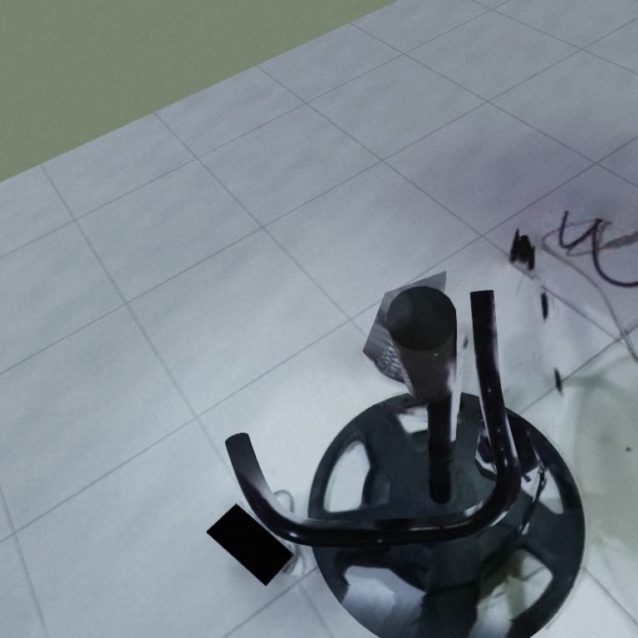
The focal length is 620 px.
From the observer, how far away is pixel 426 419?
3.771 ft

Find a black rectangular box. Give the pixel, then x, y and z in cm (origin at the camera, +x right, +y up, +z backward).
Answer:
(234,525), at (-14.8, -36.3, -108.0)

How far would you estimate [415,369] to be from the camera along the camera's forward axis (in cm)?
59.6

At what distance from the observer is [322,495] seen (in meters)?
1.086

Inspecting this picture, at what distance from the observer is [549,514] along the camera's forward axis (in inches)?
39.86

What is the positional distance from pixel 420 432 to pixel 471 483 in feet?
0.454

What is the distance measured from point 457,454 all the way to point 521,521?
5.76 inches

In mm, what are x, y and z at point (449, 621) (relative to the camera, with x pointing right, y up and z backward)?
(199, -459, -933)

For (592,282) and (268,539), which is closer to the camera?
(268,539)

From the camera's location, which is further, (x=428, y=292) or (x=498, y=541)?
(x=498, y=541)

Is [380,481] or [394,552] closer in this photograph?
[394,552]

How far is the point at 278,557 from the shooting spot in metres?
1.036

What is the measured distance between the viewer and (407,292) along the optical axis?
0.554 metres

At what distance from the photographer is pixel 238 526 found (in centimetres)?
107.9

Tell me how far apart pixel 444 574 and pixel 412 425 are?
0.272 m

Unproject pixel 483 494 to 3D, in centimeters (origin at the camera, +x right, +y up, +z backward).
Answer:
(27.1, -29.0, -101.7)

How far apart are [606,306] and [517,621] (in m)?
0.665

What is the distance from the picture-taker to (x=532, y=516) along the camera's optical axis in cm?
101.2
